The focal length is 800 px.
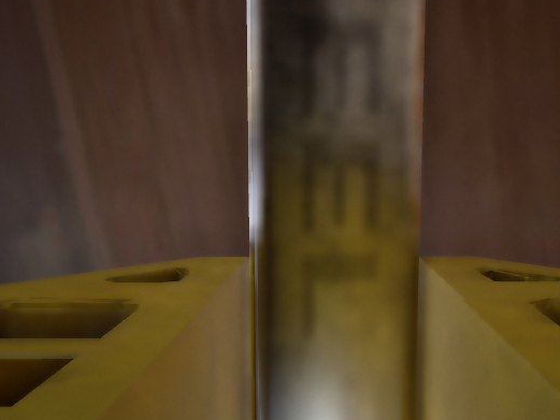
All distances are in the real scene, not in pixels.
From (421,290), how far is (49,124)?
0.063 metres

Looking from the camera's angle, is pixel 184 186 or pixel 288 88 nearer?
pixel 288 88

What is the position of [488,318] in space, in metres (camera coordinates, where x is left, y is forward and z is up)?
(-0.012, 0.047, -0.006)

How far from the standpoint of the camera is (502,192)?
11.0cm

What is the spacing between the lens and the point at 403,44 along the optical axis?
65 millimetres

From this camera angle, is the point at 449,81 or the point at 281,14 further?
the point at 449,81

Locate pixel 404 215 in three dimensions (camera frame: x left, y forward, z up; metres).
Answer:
(-0.011, 0.068, 0.000)

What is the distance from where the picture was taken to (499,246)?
4.43 inches

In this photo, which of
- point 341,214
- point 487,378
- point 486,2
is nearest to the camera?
point 487,378

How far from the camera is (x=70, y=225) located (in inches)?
4.53

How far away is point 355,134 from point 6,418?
41 millimetres

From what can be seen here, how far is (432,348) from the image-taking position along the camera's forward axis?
0.065m

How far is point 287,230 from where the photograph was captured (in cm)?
6.7

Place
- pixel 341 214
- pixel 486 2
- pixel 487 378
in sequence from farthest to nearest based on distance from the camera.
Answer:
pixel 486 2
pixel 341 214
pixel 487 378

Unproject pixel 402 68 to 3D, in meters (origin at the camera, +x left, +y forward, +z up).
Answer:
(-0.010, 0.065, 0.012)

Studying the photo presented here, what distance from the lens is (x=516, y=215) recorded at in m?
0.111

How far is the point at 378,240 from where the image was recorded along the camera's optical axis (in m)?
0.068

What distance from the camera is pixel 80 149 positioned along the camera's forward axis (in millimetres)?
112

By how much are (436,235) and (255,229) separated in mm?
51

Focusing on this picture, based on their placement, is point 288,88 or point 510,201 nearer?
point 288,88

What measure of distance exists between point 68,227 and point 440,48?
0.057 m
